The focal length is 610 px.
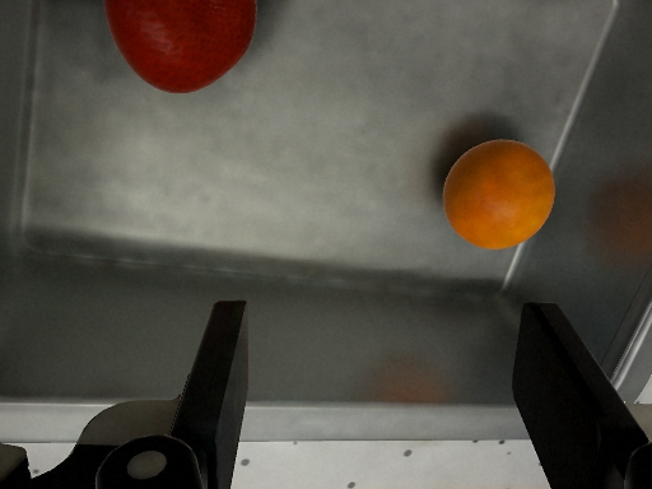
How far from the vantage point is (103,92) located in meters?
0.20

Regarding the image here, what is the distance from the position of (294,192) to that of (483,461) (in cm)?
12.4

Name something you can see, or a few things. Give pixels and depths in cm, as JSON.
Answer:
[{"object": "orange fruit", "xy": [507, 203], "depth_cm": 22.0}]

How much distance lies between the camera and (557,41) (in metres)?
0.24

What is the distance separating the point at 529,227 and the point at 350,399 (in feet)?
0.30

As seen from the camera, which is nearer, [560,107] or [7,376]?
[7,376]

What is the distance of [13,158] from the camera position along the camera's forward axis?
0.19 m

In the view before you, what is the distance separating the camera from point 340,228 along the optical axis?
0.25m

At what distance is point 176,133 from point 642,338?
0.18 m

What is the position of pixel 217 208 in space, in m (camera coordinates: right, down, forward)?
(-0.040, -0.014, 0.228)

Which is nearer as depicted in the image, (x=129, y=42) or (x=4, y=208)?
(x=129, y=42)

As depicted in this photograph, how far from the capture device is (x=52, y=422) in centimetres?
16.7

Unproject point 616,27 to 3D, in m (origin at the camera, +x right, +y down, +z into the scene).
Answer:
(0.115, -0.086, 0.243)

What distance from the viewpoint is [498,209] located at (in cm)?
22.1

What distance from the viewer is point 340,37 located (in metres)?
0.22

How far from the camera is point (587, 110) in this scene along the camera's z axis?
0.25 metres

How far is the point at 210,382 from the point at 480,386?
0.515 ft

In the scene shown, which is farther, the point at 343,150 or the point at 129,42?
the point at 343,150
